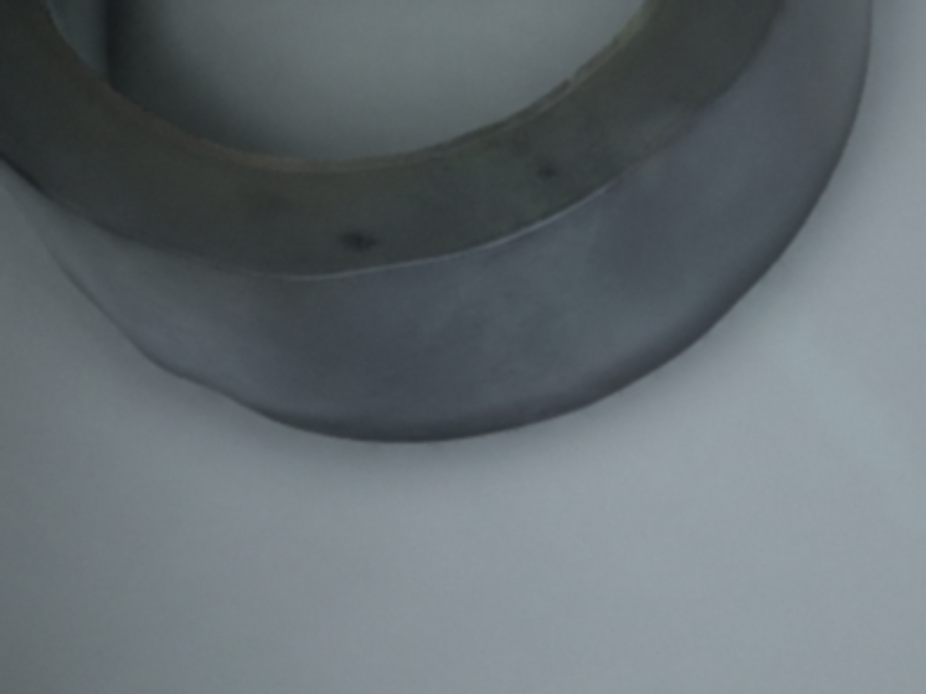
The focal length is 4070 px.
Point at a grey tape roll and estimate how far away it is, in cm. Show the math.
Location: (574, 212)
Edges: (27, 221), (805, 221)
Size in the image = 805 − 27 = 778 px
Real size ≈ 8.4 cm
Depth = focal length × real size / size in the image = 4070 × 8.4 / 778 = 43.9 cm
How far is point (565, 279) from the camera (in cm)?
41.7
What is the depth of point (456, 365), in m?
0.43
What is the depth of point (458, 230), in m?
0.40
